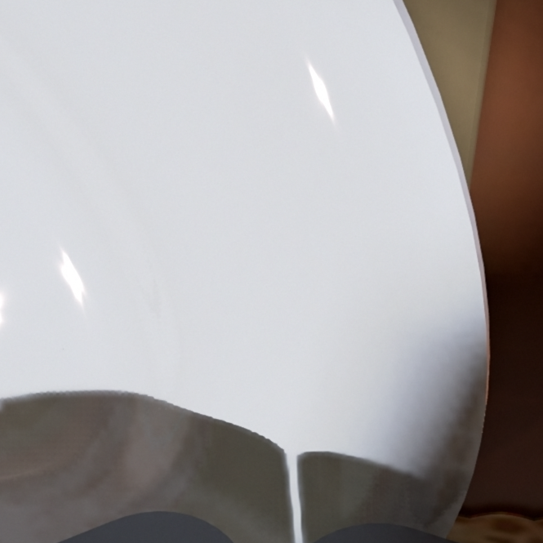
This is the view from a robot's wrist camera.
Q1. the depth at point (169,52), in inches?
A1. Roughly 2.9 in.

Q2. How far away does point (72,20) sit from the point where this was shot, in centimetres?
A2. I'd say 7.5 cm.

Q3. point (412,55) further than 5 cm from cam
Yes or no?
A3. Yes

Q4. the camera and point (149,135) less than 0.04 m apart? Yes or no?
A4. No

